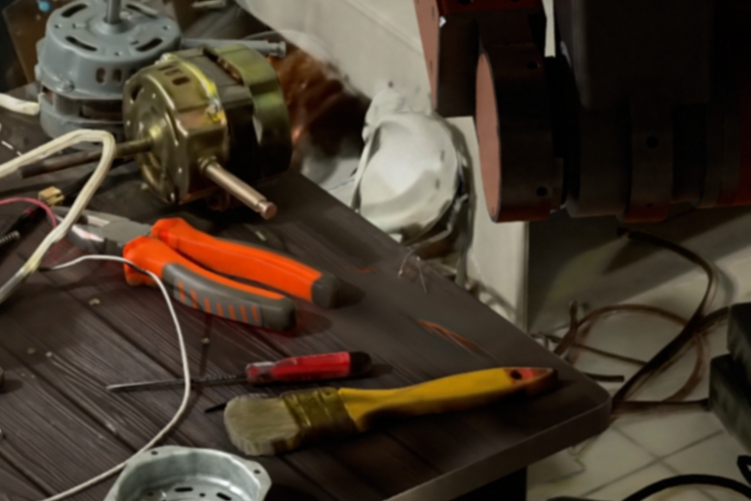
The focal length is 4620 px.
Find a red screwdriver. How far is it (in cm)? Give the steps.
Location: (358, 363)
Edges: (190, 380), (371, 361)
Span in pixels = sqrt((371 - 190)^2 + (380 - 361)^2) = 182 px
Actual span: about 11.4 cm
Depth = focal length * actual span / span in pixels = 4620 * 11.4 / 182 = 289.4 cm
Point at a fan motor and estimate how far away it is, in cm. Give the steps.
Location: (226, 145)
Edges: (196, 199), (219, 47)
Span in pixels = sqrt((219 - 196)^2 + (199 - 47)^2) = 154 px
Actual span: about 10.3 cm
Depth = focal length * actual span / span in pixels = 4620 * 10.3 / 154 = 309.0 cm
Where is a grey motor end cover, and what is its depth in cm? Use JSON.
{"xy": [173, 470], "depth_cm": 277.8}
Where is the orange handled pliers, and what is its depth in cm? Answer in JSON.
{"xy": [166, 245], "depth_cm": 297.9}
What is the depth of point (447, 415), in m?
2.847
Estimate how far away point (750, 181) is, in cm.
162.5
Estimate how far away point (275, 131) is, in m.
3.004
